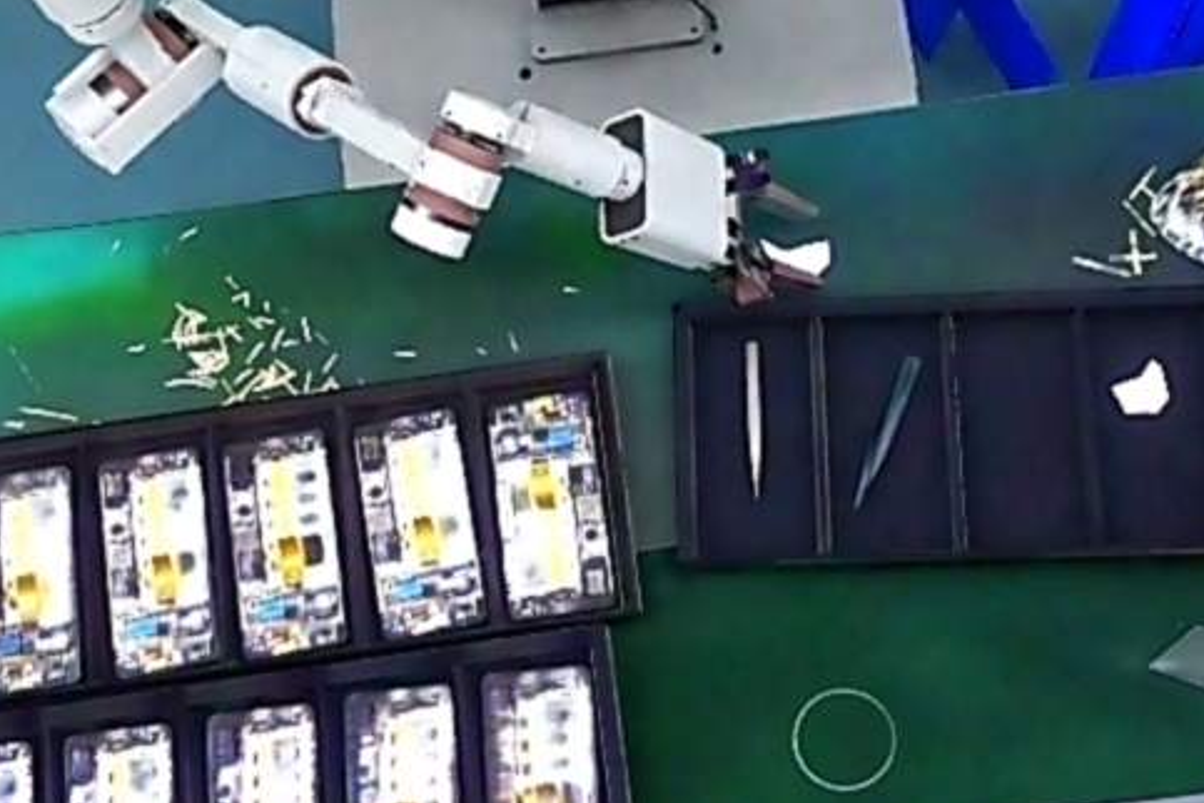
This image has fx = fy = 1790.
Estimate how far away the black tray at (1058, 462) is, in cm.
128.5
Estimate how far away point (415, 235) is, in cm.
105.6
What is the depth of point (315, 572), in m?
1.27
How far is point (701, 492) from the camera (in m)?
1.27
